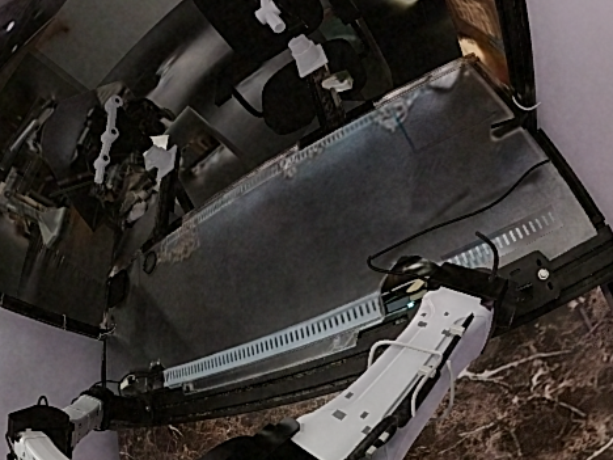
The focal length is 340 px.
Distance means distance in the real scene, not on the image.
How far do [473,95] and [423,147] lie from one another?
150 mm

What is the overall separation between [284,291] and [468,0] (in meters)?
0.719

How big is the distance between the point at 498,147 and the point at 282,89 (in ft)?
3.797

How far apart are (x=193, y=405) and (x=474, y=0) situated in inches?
40.51

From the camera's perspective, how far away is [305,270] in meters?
0.595

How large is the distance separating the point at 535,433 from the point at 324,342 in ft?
1.112

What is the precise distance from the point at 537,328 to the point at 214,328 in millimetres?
579

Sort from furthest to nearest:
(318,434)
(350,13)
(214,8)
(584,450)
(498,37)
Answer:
(214,8) > (350,13) > (498,37) > (584,450) > (318,434)

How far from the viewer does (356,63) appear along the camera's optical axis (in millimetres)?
1241

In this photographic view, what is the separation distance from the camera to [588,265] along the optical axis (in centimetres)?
34.2

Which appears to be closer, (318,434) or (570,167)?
(318,434)

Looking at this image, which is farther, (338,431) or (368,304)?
(368,304)

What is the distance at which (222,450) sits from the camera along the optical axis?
0.477 feet

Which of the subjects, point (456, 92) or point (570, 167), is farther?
point (456, 92)

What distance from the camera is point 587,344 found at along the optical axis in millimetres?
308

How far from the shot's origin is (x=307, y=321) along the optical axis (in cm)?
55.0

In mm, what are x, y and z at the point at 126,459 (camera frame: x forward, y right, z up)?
(670, -489, -590)

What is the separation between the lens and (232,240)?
73.8cm

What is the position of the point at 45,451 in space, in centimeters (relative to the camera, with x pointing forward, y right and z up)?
(28.0, -34.1, -27.4)

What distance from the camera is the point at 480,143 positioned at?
505mm

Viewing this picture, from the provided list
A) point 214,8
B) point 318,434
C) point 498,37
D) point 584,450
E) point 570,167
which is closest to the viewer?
point 318,434

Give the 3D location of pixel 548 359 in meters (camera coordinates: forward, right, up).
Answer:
(0.331, 0.300, -0.166)

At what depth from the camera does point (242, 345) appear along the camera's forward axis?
1.980 feet
